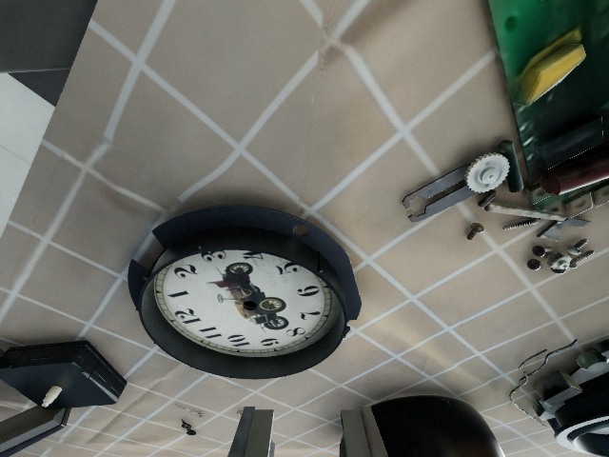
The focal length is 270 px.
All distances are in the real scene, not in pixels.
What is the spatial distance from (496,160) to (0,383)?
1.163 feet

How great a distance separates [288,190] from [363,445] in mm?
98

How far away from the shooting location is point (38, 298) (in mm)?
154

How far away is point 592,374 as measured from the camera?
0.20 m

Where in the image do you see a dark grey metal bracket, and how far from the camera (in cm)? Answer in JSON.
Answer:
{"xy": [430, 190], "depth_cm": 11.5}

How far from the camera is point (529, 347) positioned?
0.19 metres

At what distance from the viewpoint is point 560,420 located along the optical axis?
0.663 feet

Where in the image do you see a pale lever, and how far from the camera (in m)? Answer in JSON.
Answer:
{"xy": [485, 202], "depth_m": 0.117}

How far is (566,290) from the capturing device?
0.508ft

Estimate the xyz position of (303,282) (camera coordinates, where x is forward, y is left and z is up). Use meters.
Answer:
(0.136, 0.001, -0.027)

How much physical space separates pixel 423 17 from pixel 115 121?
0.370 feet

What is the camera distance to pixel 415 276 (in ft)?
0.48

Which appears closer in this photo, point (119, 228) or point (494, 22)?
point (494, 22)

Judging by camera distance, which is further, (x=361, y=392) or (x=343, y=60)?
(x=361, y=392)

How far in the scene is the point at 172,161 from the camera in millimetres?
109

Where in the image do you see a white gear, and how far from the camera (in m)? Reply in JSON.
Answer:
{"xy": [485, 175], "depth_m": 0.103}

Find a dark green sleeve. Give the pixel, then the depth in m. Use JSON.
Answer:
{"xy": [512, 184], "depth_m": 0.111}

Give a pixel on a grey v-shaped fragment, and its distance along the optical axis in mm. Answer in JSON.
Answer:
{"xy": [556, 227], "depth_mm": 126}

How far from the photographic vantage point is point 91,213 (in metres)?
0.12

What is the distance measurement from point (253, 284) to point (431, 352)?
0.14m

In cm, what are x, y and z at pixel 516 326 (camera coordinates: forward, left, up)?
(17.3, -13.7, -6.3)

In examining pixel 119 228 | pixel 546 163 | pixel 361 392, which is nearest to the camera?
pixel 546 163

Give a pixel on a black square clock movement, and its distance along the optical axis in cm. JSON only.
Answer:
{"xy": [84, 386], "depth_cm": 17.7}
